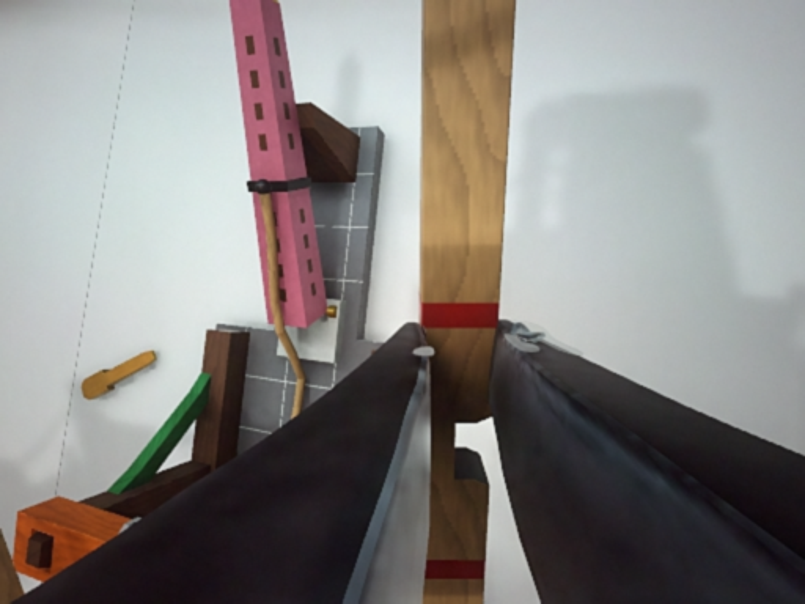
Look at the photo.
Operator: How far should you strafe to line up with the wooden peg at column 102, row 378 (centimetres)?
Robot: 22.8 to the left
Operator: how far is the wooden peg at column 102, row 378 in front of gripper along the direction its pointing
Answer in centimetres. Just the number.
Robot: 20.1
